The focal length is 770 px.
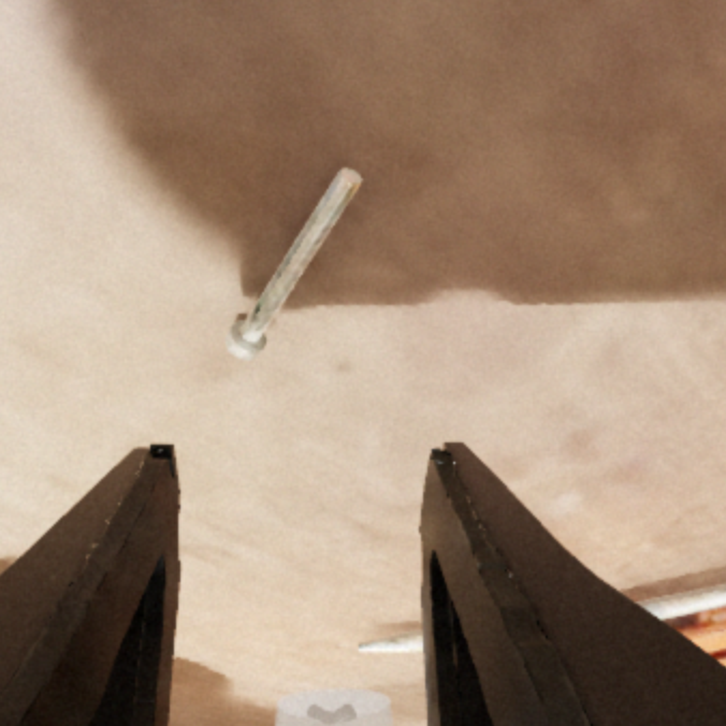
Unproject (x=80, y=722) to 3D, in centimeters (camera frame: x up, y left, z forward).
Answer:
(-2.9, 2.2, 5.5)

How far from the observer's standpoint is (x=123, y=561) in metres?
0.069

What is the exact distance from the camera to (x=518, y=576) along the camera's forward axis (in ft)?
0.210

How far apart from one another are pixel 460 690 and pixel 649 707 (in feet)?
0.132

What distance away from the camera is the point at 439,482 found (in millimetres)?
86

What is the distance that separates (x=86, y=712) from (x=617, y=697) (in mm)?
41

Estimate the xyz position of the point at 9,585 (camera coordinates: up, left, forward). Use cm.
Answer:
(-2.0, 3.0, 6.0)

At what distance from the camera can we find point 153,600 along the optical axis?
8.8 centimetres

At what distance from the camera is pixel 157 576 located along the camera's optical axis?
0.291 ft

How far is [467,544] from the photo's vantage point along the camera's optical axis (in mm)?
71

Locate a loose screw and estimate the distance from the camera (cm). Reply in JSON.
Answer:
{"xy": [248, 349], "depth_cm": 11.9}

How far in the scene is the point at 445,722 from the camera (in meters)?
0.082

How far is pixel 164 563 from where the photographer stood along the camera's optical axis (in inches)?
3.48
